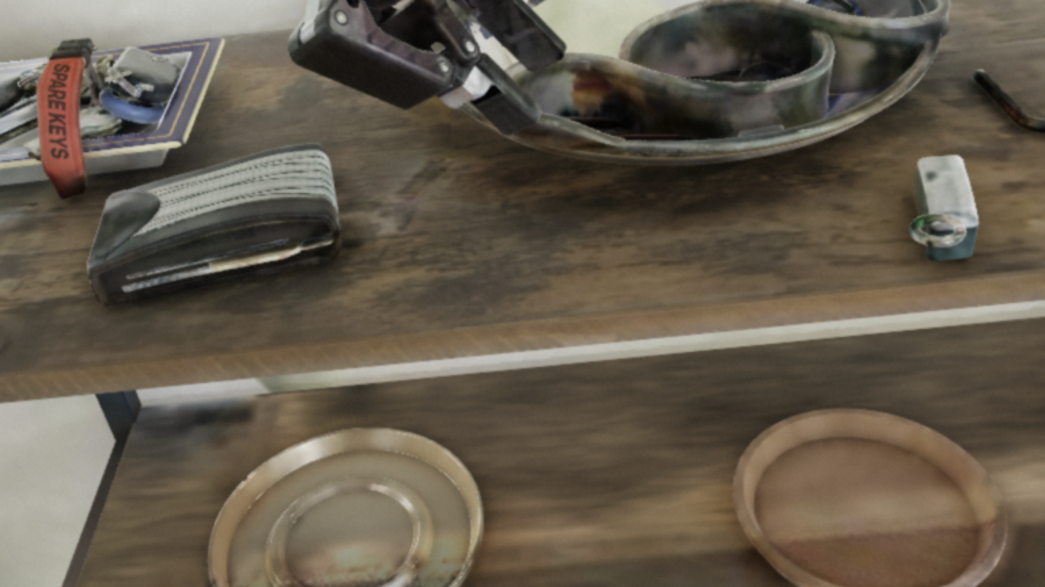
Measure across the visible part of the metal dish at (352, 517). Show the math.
Actual size ~ 20.4 cm
Edges: (212, 584), (479, 495)
Size in pixels = sqrt((479 - 212)**2 + (584 - 495)**2) = 281 px
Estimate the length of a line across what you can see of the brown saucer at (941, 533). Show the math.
Actual size ~ 17.9 cm
Edges: (736, 510), (1005, 510)
Size in pixels = 1005 - 736 = 269 px
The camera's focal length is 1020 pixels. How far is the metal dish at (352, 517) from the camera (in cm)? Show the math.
Distance from the camera = focal length * actual size / size in pixels = 1020 * 20.4 / 281 = 74.0 cm
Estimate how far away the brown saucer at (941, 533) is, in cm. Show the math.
Distance from the camera = focal length * actual size / size in pixels = 1020 * 17.9 / 269 = 67.9 cm
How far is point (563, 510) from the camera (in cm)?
77.0
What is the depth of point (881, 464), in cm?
76.1
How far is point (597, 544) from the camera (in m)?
0.741
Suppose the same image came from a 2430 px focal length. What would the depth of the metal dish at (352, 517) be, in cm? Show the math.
Distance from the camera = focal length * actual size / size in pixels = 2430 * 20.4 / 281 = 176.4 cm
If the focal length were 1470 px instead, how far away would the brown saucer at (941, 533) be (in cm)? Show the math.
Distance from the camera = focal length * actual size / size in pixels = 1470 * 17.9 / 269 = 97.8 cm
